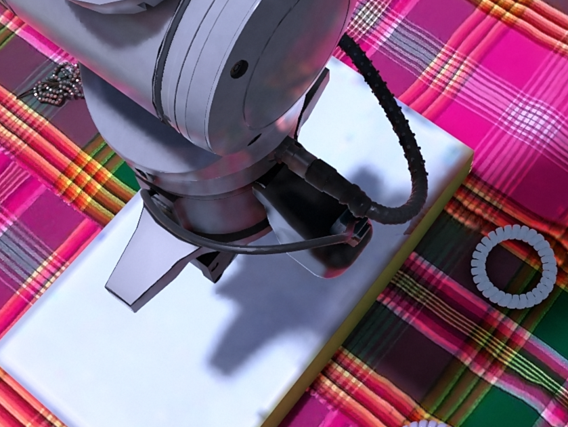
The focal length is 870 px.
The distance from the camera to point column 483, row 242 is 56.0cm.
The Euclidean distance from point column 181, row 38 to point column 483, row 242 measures 37.3cm.
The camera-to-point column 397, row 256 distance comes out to 53.8cm.
